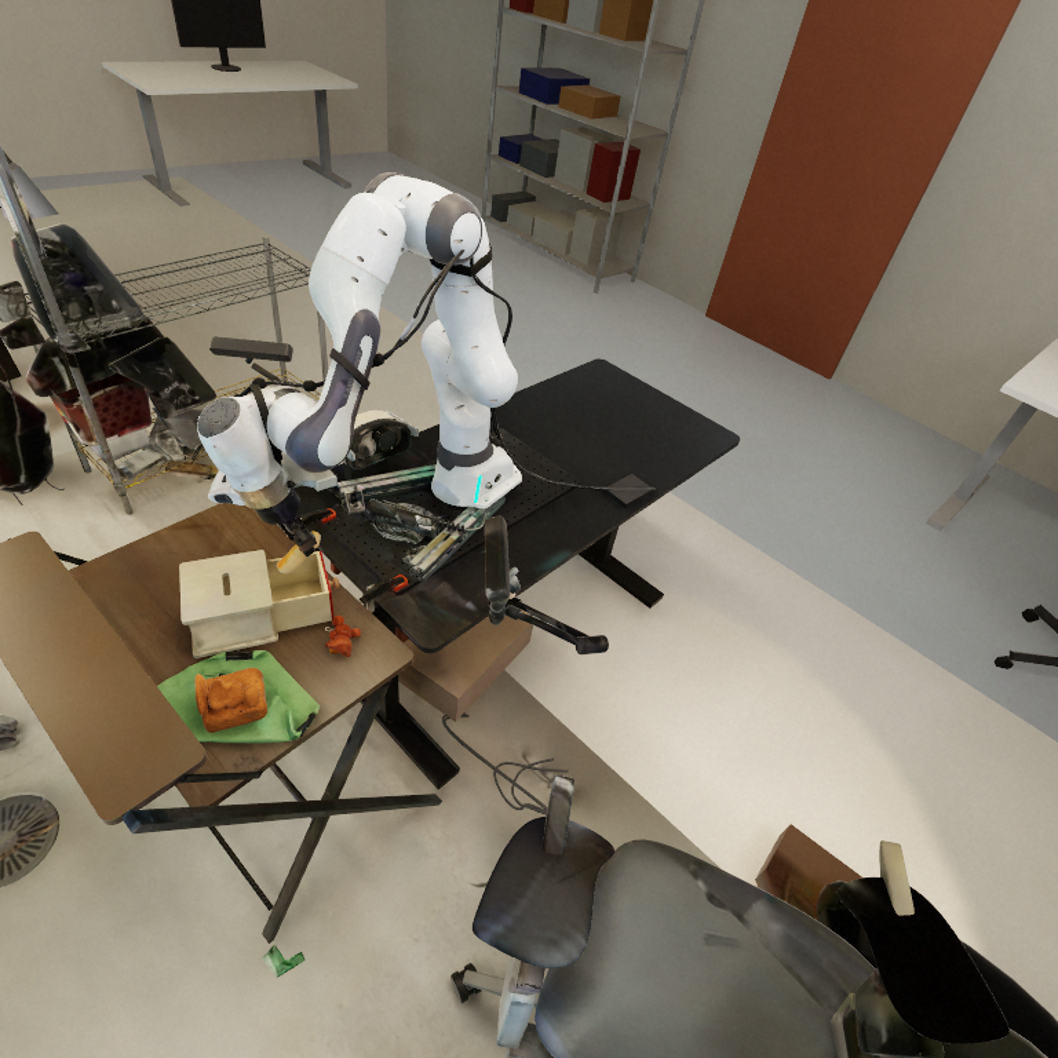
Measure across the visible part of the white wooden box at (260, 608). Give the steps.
Real size ≈ 18.2 cm
Edges: (251, 551), (266, 643)
Size in pixels = √((266 - 251)² + (643 - 551)²) = 93 px
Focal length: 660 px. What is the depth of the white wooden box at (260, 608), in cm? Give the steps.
Distance from the camera = focal length · real size / size in pixels = 660 · 18.2 / 93 = 129.2 cm
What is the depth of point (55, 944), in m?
1.47
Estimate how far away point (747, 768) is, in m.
2.03
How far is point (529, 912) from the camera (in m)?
0.90
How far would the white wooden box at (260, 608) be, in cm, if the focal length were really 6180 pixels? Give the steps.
Distance from the camera = focal length · real size / size in pixels = 6180 · 18.2 / 93 = 1209.4 cm
